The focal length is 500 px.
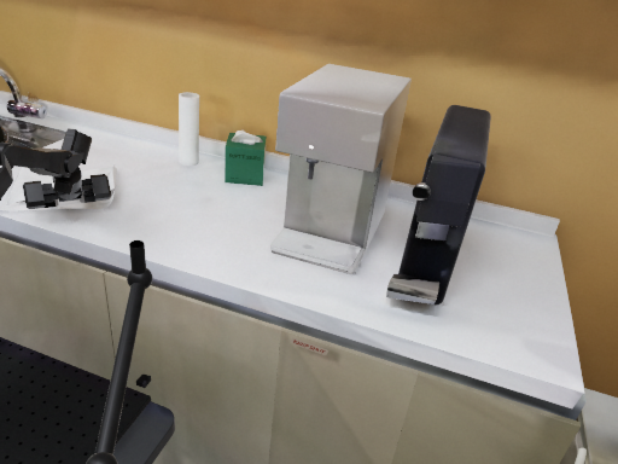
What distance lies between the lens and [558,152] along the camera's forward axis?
131.8cm

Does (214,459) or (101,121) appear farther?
(101,121)

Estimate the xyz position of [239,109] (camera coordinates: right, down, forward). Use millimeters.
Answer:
(-217, -384, 1567)

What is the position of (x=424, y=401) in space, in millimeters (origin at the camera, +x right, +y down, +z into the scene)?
(244, 360, 1061)

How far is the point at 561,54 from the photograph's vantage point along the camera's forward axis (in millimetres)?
1213

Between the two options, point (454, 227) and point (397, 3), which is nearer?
point (454, 227)

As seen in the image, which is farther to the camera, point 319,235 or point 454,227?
point 319,235

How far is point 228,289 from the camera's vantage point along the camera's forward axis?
1.081 metres

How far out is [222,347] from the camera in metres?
1.192

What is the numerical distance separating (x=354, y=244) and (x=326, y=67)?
0.442 metres

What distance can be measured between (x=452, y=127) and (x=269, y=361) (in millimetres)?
665

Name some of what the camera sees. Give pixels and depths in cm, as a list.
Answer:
- drip tray (309, 241): 121.2 cm
- green tissue box (249, 169): 146.9 cm
- black coffee machine (459, 132): 105.1 cm
- white paper roll (190, 140): 152.4 cm

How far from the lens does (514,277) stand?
1211 mm

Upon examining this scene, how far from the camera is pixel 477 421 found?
103.8 cm

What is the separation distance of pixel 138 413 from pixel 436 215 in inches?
25.11

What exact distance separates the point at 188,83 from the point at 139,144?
0.893 feet

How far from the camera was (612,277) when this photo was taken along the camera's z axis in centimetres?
142.2

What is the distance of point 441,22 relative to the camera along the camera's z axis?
1267 mm
